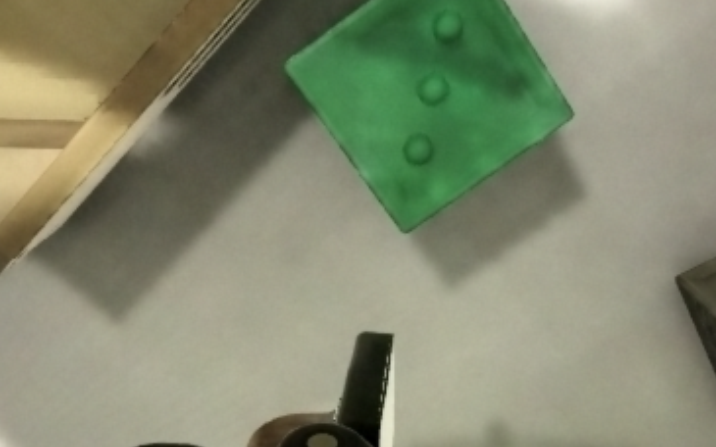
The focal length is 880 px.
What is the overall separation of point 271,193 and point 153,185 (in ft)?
0.121

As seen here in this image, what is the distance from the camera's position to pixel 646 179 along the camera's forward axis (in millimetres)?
283

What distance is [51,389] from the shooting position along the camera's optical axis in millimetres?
302

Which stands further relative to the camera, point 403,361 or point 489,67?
point 403,361

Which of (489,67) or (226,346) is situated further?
(226,346)

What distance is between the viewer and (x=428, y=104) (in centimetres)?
22.5

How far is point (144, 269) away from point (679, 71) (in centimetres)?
18.2

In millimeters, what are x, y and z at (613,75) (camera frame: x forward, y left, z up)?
(275, -80, 46)

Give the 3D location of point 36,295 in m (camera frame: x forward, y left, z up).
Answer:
(0.294, 0.105, -0.024)

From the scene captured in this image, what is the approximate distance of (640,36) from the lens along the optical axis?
10.71 inches

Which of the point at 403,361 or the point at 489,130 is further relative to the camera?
the point at 403,361

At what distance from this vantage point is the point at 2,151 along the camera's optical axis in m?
0.228

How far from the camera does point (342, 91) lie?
224 millimetres

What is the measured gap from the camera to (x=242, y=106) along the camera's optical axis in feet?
0.912

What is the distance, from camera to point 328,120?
224 millimetres

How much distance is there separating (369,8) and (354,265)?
0.099 m

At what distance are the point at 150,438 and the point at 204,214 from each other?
8.3 centimetres

